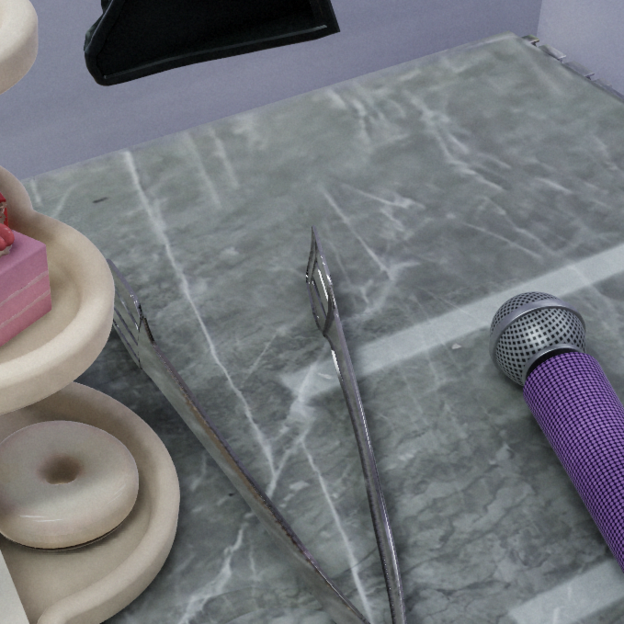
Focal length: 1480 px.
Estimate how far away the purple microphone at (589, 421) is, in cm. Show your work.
Real size ≈ 3.9 cm
Edges: (551, 445), (621, 402)
Apparent size = √((621 − 551)² + (445 − 402)²) = 82 px
Distance from the camera = focal length × real size ÷ apparent size = 1480 × 3.9 ÷ 82 = 70.4 cm
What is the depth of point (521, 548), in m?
0.69
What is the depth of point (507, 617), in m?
0.66
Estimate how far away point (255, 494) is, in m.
0.69
